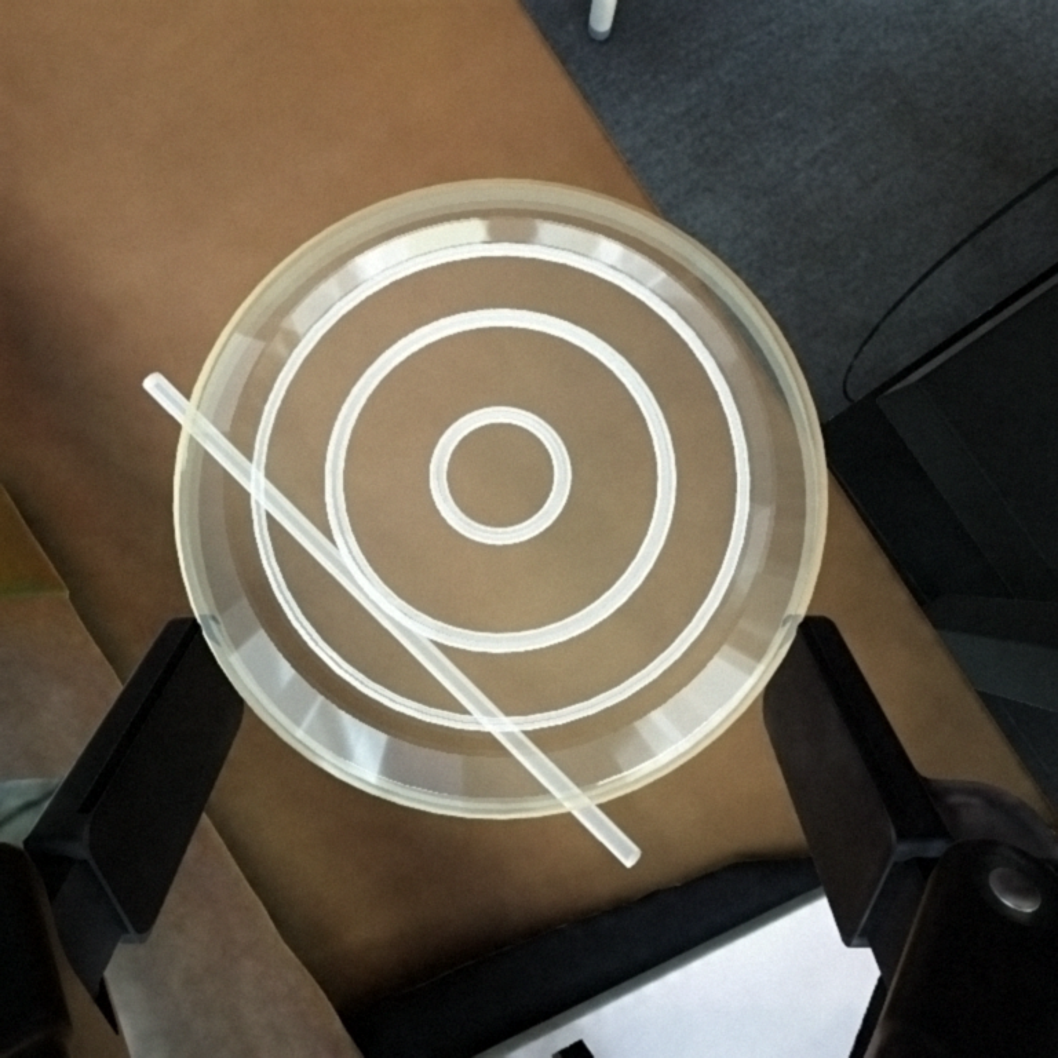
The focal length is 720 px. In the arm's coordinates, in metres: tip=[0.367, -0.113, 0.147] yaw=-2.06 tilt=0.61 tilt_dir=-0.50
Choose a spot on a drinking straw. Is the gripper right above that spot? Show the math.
Drinking straw: at (588, 817)
Spot straight below the gripper: (511, 589)
Error right in the picture: about 0.022 m
Error up in the picture: about -0.062 m
Picture right, in the arm's axes = (cos(yaw), sin(yaw)) = (cos(-2.06), sin(-2.06)) = (-0.470, -0.883)
Picture up, in the arm's axes = (-sin(yaw), cos(yaw)) = (0.883, -0.470)
Move = error right * picture right + error up * picture up = 0.022 * (-0.470, -0.883) + (-0.062) * (0.883, -0.470) = (-0.065, 0.010) m
Goal = tip + move = (0.367, -0.113) + (-0.065, 0.010) = (0.302, -0.103) m
Distance to move = sqrt((-0.065)^2 + 0.010^2) = 0.066 m
Lined up (within 0.02 m)? 0.066 >= 0.02, so no
